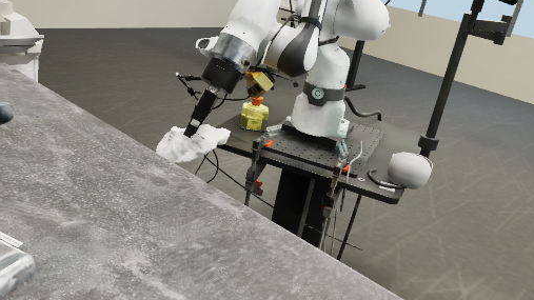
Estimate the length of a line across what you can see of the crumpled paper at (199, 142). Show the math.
Physical size ≈ 14.9 cm
Edges: (157, 146), (226, 141)
Size in the image = √((226 - 157)² + (146 - 141)²) = 69 px
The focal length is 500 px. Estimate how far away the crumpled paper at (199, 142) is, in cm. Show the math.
Distance = focal length × physical size / size in the image = 500 × 14.9 / 69 = 108.0 cm
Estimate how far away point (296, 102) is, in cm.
148.6
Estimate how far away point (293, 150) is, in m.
1.423
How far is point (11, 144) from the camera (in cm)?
91.4
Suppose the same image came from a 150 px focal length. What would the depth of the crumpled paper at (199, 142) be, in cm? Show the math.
Distance = focal length × physical size / size in the image = 150 × 14.9 / 69 = 32.4 cm
